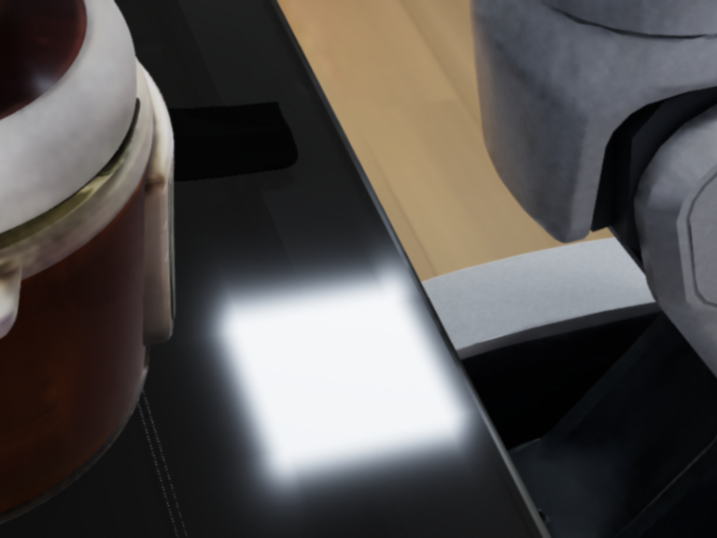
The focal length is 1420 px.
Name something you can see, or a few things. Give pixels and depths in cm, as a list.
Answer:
- thin black sheet (199, 145): 102.3 cm

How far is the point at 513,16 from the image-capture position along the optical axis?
0.937 meters

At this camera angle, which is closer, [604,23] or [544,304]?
[604,23]

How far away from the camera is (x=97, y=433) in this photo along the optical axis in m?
0.786

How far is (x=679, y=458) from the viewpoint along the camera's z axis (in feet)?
4.489

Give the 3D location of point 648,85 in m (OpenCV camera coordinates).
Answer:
(0.182, -0.115, 0.895)

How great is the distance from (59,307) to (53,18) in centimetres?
14.1

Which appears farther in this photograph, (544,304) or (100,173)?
(544,304)

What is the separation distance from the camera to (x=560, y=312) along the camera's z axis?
58.63 inches

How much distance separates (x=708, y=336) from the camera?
1.081 metres

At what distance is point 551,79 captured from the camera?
0.917 meters

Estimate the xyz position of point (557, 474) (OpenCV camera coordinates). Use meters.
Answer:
(0.204, 0.209, 1.454)

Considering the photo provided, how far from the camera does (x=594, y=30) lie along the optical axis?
0.892 metres

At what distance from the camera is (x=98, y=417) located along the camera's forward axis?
77.6 cm

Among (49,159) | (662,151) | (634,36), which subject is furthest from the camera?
(662,151)

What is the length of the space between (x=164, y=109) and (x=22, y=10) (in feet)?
0.344

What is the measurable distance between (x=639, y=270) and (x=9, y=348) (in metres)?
0.999

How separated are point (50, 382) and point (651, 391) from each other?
828 millimetres
